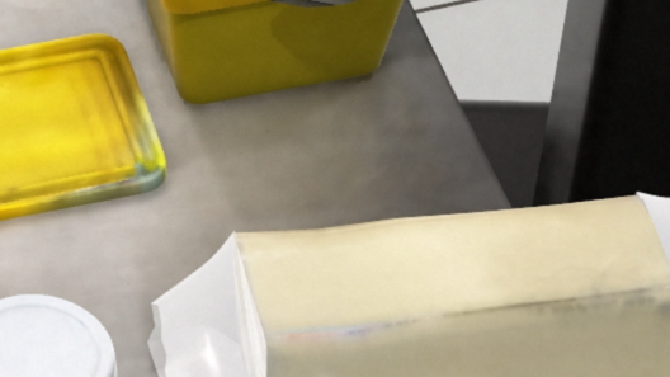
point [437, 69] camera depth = 2.14 meters
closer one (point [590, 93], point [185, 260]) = point [185, 260]
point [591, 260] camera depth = 1.94 meters
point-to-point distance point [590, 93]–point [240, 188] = 0.48 meters
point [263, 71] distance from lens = 2.10 meters
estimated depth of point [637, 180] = 2.55 meters
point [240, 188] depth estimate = 2.07 meters
